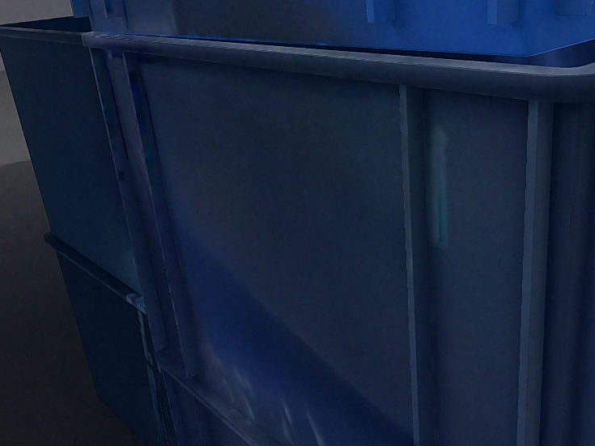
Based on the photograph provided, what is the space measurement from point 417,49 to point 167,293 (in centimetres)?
37.0

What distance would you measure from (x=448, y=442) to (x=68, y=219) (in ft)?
2.21

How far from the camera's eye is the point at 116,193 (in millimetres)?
696

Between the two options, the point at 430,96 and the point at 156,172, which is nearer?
the point at 430,96

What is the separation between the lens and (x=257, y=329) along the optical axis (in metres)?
0.45

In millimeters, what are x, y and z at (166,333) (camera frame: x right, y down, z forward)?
(-119, 101, 598)

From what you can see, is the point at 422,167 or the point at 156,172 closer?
the point at 422,167

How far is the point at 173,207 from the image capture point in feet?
1.62

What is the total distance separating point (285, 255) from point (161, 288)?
0.714 feet

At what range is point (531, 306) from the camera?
0.777ft

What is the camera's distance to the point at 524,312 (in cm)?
24.0

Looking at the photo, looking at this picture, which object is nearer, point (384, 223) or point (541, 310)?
point (541, 310)

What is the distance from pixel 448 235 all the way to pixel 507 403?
7.9cm

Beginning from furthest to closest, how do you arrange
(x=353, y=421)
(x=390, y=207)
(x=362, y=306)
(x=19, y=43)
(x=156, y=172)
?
(x=19, y=43) → (x=156, y=172) → (x=353, y=421) → (x=362, y=306) → (x=390, y=207)

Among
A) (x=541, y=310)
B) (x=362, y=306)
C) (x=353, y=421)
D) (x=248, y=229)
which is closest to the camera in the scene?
(x=541, y=310)

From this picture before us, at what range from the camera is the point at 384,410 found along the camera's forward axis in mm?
355

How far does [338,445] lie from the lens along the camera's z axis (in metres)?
0.41

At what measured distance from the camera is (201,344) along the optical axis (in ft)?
1.77

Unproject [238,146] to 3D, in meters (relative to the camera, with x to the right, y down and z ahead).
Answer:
(-0.035, -0.045, 0.389)

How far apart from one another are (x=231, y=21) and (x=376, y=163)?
119mm

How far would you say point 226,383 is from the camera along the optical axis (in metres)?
0.52

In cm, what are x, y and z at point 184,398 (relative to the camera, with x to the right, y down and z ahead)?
(-10.7, 16.7, 62.3)

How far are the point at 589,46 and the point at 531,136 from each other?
2.197 feet
